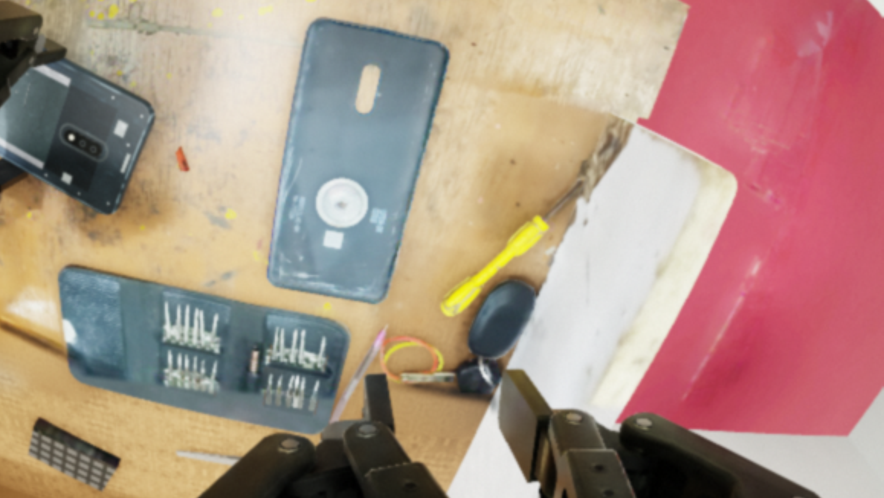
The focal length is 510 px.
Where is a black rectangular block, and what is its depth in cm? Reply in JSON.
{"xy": [45, 445], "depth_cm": 38.2}
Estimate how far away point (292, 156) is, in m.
0.28
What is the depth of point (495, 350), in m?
0.34
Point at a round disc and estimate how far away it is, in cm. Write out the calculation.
Location: (333, 194)
Edges: (316, 203), (367, 203)
Span in the image = 367 - 316 = 51 px
Physical span ≈ 3.1 cm
Depth = focal length * physical span / span in the image = 510 * 3.1 / 51 = 31.0 cm
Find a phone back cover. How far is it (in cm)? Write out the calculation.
Location: (333, 260)
Edges: (284, 148), (419, 175)
Span in the image = sqrt((419 - 284)^2 + (175 - 148)^2) = 138 px
Physical span ≈ 7.9 cm
Depth = focal length * physical span / span in the image = 510 * 7.9 / 138 = 29.2 cm
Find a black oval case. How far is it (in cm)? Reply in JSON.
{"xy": [495, 318], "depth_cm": 32.7}
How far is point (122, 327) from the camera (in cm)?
33.0
